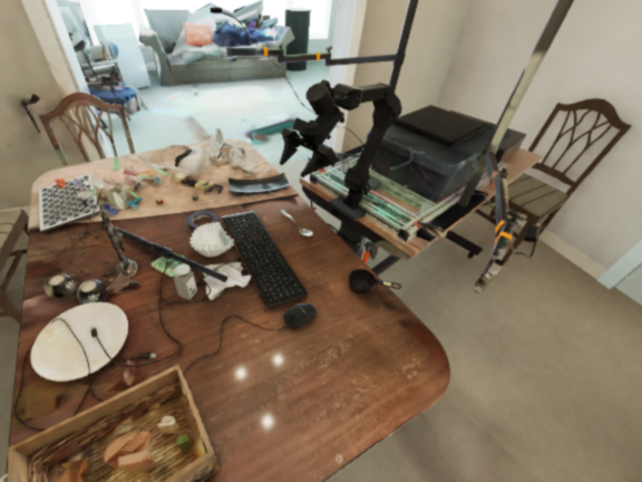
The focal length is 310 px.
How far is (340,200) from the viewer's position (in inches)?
50.06

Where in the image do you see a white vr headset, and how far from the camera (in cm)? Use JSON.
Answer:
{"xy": [187, 160], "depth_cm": 129.0}

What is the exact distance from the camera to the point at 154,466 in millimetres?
572

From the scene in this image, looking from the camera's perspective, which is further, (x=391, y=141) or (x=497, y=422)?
(x=497, y=422)

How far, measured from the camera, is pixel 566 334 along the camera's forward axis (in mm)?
1948

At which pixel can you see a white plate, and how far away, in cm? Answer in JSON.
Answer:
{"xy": [64, 357], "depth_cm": 69.5}

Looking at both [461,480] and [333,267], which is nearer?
[333,267]

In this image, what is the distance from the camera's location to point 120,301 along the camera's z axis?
84.0 cm

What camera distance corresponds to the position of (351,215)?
120.2 centimetres

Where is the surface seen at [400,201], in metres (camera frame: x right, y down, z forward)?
(0.323, -0.166, 1.342)

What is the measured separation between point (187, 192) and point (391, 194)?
0.88 metres

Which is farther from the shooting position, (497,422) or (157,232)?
(497,422)

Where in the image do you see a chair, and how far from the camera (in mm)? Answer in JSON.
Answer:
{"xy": [528, 203], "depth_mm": 2101}

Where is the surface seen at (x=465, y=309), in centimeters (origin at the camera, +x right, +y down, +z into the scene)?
(85.2, 41.3, 198.4)

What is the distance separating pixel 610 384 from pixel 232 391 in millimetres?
1979

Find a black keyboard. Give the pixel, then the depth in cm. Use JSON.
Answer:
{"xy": [271, 287], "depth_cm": 92.9}

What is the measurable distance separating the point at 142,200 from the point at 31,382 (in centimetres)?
73.8

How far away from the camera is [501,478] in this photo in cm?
135.6

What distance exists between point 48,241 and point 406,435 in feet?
5.36

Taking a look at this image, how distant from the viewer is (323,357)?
0.81m

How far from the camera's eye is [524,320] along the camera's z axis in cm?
198.0
